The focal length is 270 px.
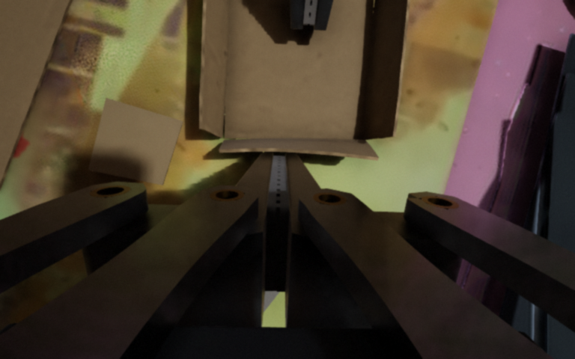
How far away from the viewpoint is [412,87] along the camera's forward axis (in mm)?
128

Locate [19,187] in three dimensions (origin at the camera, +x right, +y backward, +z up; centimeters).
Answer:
(-12.3, -12.2, -0.4)

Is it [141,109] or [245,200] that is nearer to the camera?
[245,200]

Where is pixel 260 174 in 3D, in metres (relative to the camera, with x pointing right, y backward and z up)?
(-0.008, -0.076, 0.001)

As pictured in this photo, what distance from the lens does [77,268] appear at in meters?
0.12

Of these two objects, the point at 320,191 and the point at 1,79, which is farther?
the point at 1,79

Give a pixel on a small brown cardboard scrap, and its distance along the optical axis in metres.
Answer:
(119, 148), 0.121 metres

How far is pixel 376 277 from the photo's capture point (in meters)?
0.03

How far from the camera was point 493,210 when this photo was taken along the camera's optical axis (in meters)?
0.13

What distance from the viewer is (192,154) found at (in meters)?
0.12

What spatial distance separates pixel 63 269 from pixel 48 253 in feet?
0.41

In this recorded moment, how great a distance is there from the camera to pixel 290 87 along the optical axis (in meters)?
0.12

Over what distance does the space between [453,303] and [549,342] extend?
14.5cm

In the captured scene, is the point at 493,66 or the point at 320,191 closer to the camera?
the point at 320,191

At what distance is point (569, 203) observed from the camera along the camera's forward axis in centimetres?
11.6

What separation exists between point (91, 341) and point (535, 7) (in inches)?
7.91

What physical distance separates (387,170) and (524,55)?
0.293ft

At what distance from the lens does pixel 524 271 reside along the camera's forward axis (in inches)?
1.21
